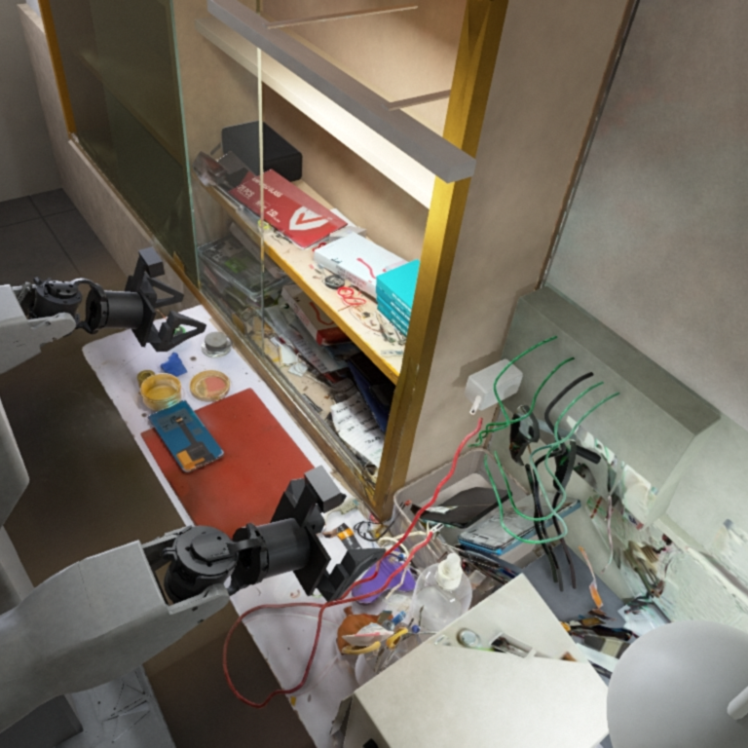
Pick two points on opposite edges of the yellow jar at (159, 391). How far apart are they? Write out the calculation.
True size ~ 6.6 cm
Edges: (142, 397), (181, 384)
Size in the image = sqrt((181 - 142)**2 + (397 - 384)**2) = 41 px
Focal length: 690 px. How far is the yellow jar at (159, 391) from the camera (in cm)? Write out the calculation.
Depth = focal length * true size / size in the image = 690 * 6.6 / 41 = 111.1 cm
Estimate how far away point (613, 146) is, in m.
0.696
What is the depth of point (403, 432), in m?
0.869
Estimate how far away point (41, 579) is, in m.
1.638
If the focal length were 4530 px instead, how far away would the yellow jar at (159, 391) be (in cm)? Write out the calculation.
Depth = focal length * true size / size in the image = 4530 * 6.6 / 41 = 729.2 cm
